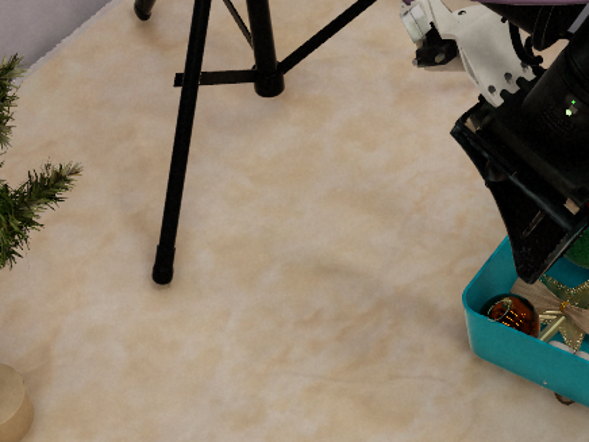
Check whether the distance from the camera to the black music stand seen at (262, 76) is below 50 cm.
nope
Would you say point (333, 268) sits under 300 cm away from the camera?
yep
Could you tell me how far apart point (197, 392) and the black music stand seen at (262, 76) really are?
The vector from point (197, 392) to the black music stand seen at (262, 76) has a length of 28.1 cm.
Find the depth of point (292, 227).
The distance between the camera and point (292, 227) comes out to 115.0 cm.
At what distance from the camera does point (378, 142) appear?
Seen from the camera, point (378, 142) lies at a depth of 120.8 cm.
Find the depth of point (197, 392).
The distance between the lens and point (197, 392) is 104.5 cm.
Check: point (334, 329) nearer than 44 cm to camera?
nope
